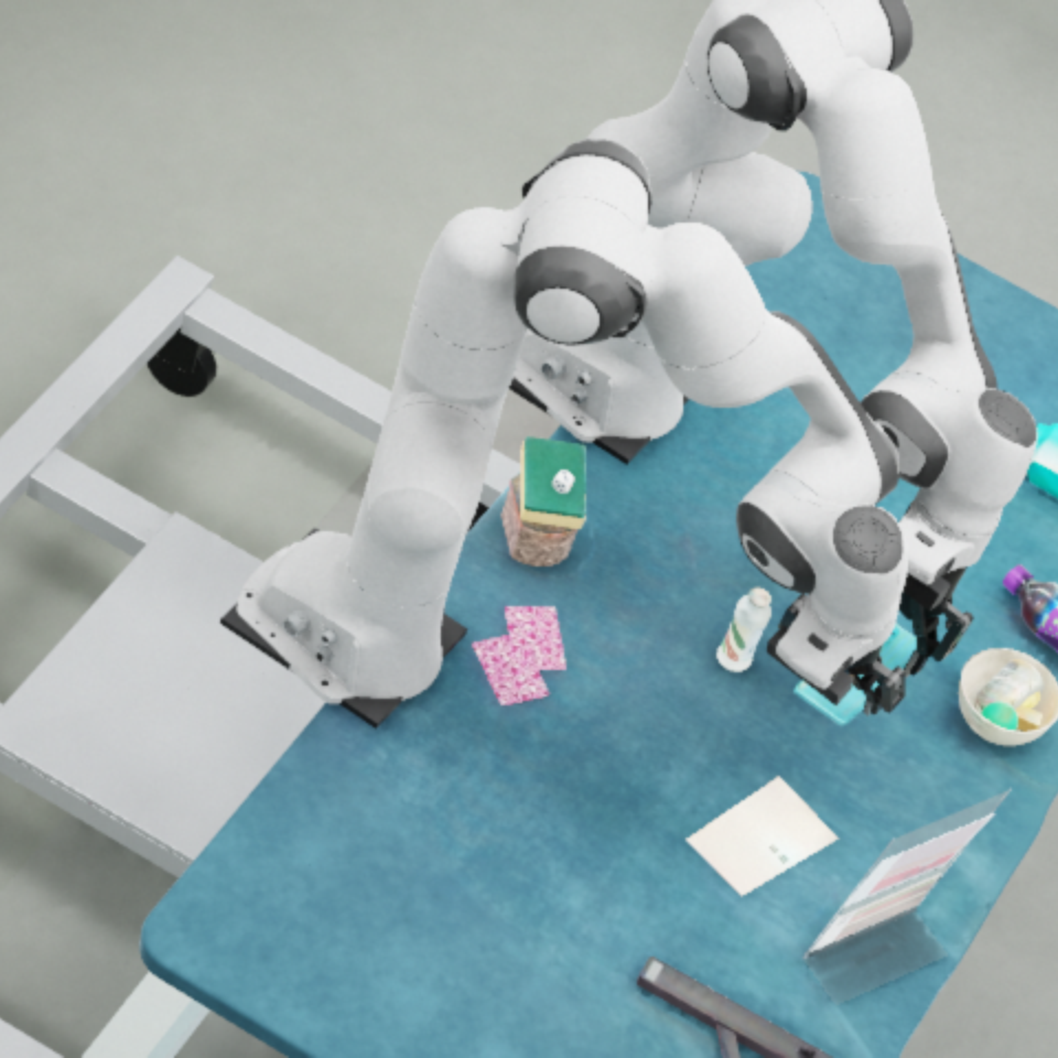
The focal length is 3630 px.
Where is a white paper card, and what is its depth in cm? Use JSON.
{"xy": [783, 825], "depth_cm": 380.7}
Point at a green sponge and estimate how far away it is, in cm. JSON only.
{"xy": [538, 492], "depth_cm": 388.8}
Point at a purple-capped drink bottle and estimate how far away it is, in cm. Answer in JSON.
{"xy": [1039, 611], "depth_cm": 402.9}
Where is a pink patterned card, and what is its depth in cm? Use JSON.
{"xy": [536, 618], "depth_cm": 391.0}
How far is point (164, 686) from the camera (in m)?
4.420
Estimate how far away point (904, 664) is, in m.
3.832
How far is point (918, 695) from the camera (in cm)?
396.9
